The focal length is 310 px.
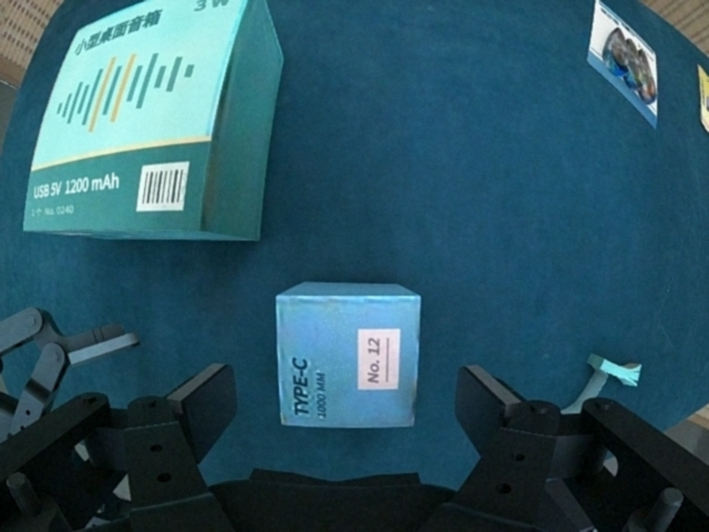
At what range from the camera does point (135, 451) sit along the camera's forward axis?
0.120 feet

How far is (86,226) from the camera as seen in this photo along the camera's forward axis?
0.124 m

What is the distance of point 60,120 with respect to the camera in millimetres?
121

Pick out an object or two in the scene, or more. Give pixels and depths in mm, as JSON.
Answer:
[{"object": "small light blue box", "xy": [357, 326], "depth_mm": 143}, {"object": "flared strip", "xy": [632, 375], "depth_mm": 210}]

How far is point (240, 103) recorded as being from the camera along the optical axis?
15.1cm

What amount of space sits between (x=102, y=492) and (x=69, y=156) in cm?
18.4

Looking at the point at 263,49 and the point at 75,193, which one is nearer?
the point at 75,193

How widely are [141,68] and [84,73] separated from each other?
0.061m

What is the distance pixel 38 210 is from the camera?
0.403 ft

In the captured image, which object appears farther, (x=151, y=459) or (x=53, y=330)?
(x=53, y=330)

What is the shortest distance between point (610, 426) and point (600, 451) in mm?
13

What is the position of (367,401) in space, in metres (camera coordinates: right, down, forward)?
(0.006, 0.068, 0.144)

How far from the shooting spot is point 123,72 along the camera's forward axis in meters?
0.121

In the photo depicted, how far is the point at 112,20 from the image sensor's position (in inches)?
4.71

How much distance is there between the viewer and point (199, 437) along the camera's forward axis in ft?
0.244

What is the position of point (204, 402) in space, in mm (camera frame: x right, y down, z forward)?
(-46, 42, 81)

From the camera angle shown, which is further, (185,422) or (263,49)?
(263,49)

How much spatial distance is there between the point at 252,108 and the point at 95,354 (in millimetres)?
165
